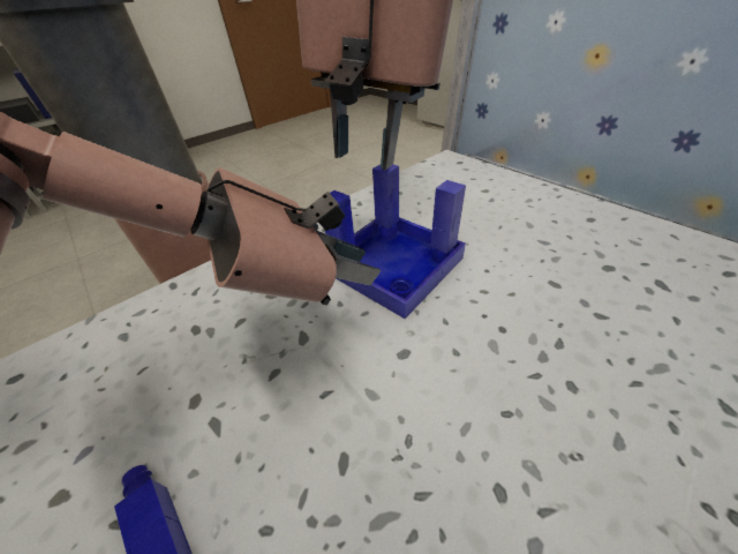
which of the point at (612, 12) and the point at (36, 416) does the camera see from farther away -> the point at (612, 12)
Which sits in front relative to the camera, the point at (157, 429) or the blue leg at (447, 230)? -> the point at (157, 429)
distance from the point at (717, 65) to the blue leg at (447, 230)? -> 52.0 cm
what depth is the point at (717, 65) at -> 50.6 cm
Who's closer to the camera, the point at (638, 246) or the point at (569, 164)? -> the point at (638, 246)
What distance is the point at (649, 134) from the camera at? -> 60.5 cm
